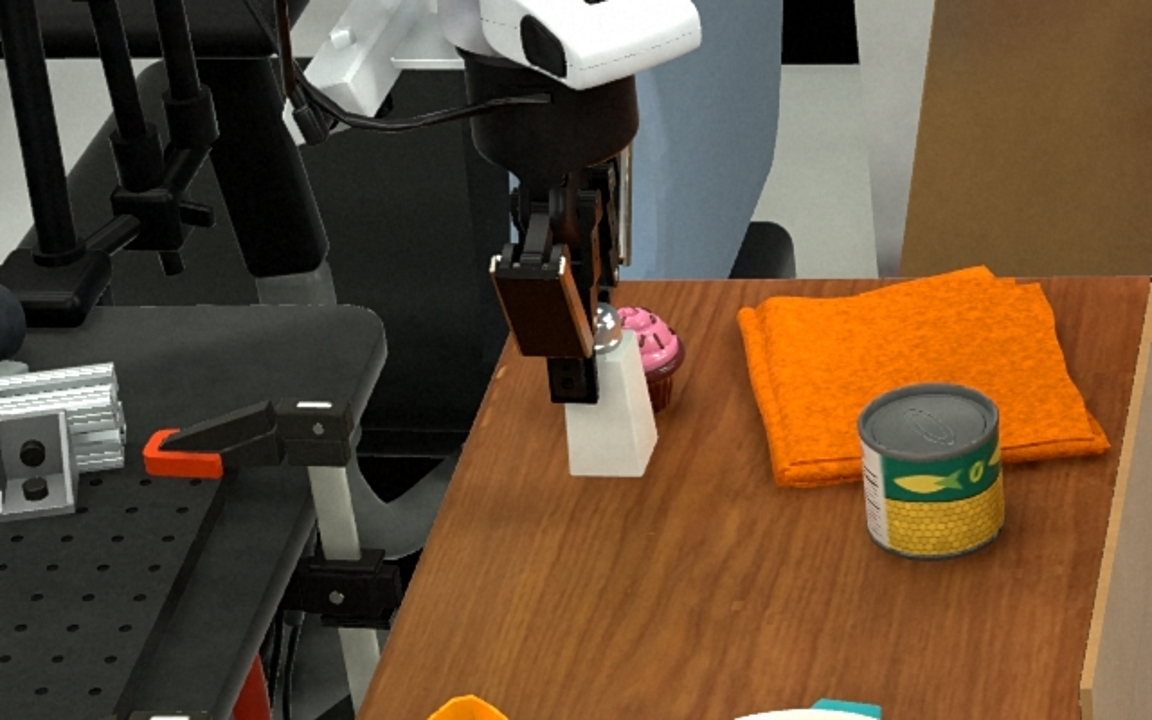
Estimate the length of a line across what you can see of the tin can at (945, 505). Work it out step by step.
Real span ~ 6.3 cm
Opposite edges: (866, 512), (1004, 500)
Span in pixels = sqrt((1004 - 866)**2 + (512 - 500)**2) = 139 px
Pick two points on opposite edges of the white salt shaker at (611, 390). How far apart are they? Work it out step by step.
Real span ~ 8.2 cm
Opposite edges: (611, 306), (611, 477)
Span in pixels = 477 - 306 = 171 px
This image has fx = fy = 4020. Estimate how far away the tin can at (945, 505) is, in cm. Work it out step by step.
Depth = focal length * real span / span in pixels = 4020 * 6.3 / 139 = 182.2 cm
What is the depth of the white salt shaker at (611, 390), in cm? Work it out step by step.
Depth = focal length * real span / span in pixels = 4020 * 8.2 / 171 = 192.8 cm
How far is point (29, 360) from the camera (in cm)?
211.7
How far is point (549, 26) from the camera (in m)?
1.696
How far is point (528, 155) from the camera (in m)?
1.766
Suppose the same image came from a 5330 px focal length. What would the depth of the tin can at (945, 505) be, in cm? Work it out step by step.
Depth = focal length * real span / span in pixels = 5330 * 6.3 / 139 = 241.6 cm
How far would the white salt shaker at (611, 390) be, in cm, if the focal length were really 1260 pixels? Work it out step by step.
Depth = focal length * real span / span in pixels = 1260 * 8.2 / 171 = 60.4 cm
